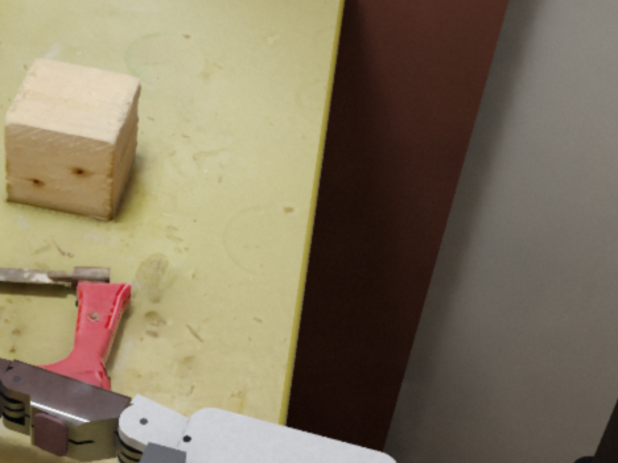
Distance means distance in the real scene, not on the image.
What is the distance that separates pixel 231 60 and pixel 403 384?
733 mm

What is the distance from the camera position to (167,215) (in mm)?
1085

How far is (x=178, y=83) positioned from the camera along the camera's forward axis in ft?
3.945

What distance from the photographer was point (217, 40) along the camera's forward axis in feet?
4.116

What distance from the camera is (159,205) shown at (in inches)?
42.99

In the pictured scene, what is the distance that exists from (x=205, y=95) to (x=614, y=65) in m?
0.507

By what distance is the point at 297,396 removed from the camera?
5.994 ft

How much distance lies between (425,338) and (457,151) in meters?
0.339

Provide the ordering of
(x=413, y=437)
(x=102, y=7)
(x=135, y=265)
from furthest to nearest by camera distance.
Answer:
(x=413, y=437)
(x=102, y=7)
(x=135, y=265)

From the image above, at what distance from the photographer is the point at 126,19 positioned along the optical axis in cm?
125.8

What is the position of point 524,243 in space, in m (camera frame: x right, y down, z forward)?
(0.251, 0.014, 1.674)

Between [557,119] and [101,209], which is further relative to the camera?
[557,119]

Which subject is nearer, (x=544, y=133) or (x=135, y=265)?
(x=135, y=265)

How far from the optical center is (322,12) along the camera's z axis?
1.309 m

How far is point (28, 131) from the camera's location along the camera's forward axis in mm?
1020

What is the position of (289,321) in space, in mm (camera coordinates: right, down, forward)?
(-13, 63, 1024)

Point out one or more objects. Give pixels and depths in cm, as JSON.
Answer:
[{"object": "light wooden block", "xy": [91, 122], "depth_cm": 102.9}, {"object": "hacksaw", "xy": [94, 347], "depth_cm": 95.0}]

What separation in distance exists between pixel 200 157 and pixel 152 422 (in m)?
0.333
